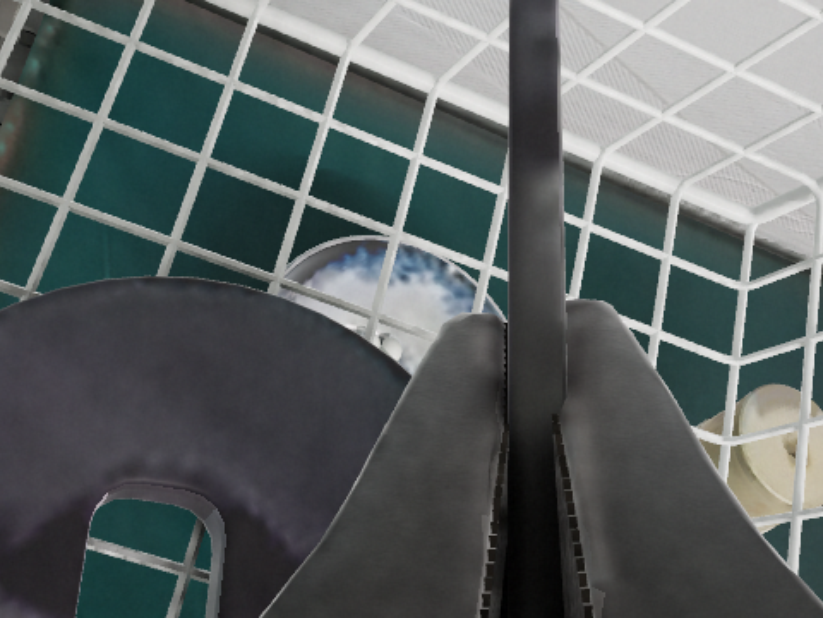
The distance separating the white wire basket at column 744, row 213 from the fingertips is 13.0 cm.
